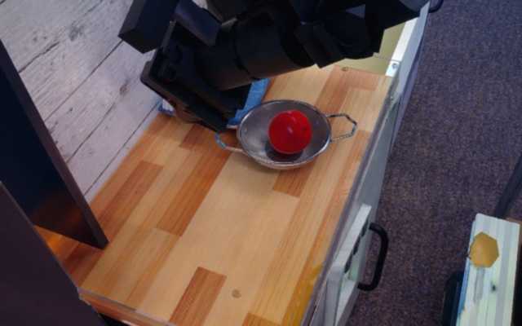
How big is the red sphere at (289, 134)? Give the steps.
Actual size ≈ 4.5 cm
Endpoints: (289, 110), (289, 154)
Apparent size = 154 − 110 = 44 px
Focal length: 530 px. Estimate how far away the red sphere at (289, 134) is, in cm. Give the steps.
Distance = focal length × actual size ÷ apparent size = 530 × 4.5 ÷ 44 = 54.2 cm
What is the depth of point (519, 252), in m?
0.885
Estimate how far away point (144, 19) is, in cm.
40.5
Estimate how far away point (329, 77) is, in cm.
65.4
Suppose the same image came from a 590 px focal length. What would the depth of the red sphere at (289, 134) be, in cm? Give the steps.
Distance = focal length × actual size ÷ apparent size = 590 × 4.5 ÷ 44 = 60.3 cm
